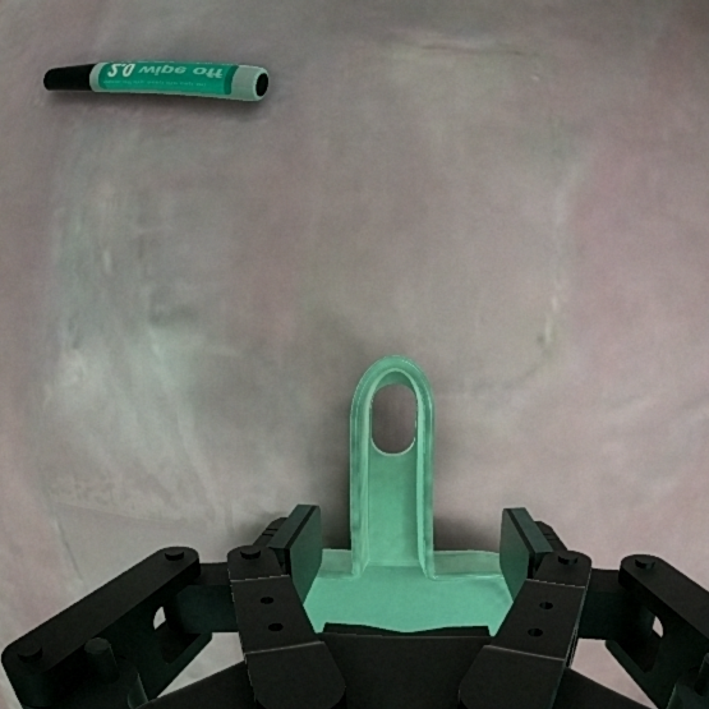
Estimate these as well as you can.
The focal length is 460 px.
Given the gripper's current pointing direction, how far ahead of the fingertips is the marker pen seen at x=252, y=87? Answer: 0.031 m or so.
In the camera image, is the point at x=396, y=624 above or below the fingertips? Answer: The point at x=396, y=624 appears below the fingertips in the camera image.
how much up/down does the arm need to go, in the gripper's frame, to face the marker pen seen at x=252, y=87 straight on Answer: Approximately 0.174 m up.
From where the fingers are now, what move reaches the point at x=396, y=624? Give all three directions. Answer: Head 0.007 m left, 0.064 m down and 0.042 m forward.
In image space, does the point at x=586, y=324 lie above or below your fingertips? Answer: In the photo, the point at x=586, y=324 is above the fingertips.
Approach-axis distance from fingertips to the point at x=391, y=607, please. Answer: 0.042 m along the approach axis.
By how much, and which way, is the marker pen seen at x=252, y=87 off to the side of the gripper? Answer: Approximately 0.069 m left.
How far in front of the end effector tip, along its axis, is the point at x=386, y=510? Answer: Approximately 0.020 m.
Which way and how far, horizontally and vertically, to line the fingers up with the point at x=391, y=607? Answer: Translate 0.009 m left and 0.055 m down.
